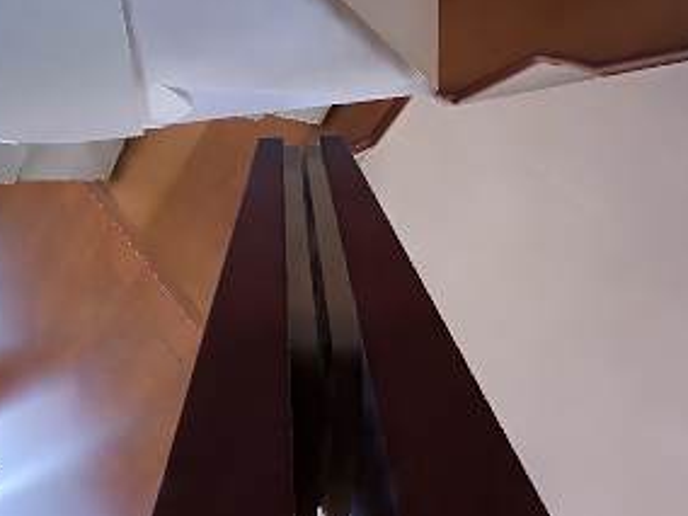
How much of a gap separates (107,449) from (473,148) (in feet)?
5.501

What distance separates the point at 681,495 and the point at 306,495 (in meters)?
0.218

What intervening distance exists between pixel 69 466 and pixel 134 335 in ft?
2.119

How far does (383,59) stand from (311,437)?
0.043 m

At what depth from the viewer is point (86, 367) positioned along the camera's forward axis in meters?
1.470

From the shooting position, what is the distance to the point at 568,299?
0.670ft

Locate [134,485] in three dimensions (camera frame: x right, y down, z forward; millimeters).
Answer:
(-684, 730, 1451)

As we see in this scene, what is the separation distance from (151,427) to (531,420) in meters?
1.426

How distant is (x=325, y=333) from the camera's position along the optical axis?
0.033 metres

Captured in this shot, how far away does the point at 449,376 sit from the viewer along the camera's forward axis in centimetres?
2.9

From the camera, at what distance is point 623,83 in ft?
0.607

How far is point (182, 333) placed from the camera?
50.59 inches

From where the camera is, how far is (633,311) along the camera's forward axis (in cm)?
19.7

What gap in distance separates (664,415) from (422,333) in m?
0.209

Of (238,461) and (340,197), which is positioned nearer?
(238,461)

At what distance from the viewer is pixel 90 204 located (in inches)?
53.50

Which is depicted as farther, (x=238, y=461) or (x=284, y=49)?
(x=284, y=49)

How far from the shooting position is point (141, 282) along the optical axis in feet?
4.330

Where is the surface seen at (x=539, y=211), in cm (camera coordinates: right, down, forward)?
(7.7, -2.0, 20.2)

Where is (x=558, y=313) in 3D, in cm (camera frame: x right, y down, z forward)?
(8.5, 2.2, 20.6)
